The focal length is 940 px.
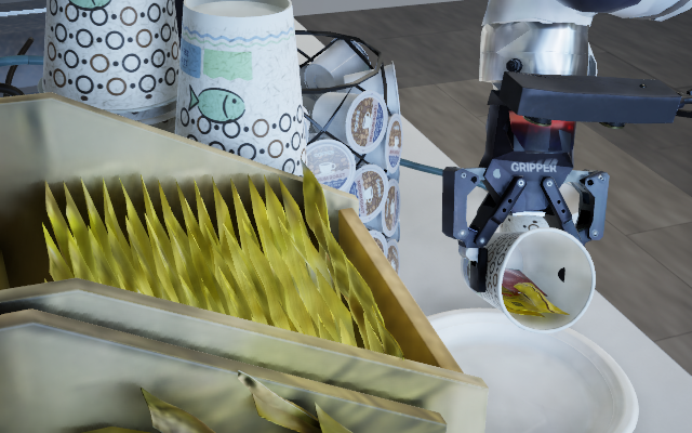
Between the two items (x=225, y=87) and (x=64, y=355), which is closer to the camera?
(x=64, y=355)

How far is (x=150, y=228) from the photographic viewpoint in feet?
1.324

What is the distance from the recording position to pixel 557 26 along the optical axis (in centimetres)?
73.4

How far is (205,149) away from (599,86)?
36.3cm

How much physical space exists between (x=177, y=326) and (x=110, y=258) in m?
0.140

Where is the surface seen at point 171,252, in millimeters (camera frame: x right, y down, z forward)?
(-82, 17, 442)

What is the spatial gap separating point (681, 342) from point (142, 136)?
2.156m

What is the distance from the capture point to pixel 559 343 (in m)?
0.879

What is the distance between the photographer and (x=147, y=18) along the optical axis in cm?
52.4

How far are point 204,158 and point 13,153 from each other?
87mm

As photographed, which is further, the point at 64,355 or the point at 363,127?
the point at 363,127

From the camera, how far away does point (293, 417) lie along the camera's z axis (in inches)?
12.15

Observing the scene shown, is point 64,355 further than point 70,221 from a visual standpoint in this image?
No

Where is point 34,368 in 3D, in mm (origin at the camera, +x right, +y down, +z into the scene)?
(-91, 44, 276)

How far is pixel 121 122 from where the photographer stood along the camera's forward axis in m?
0.431

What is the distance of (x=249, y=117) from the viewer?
50.3cm

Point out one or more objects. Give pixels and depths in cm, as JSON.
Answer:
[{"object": "yellow sachets", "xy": [178, 271], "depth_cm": 41.0}]

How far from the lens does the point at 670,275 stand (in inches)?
103.10
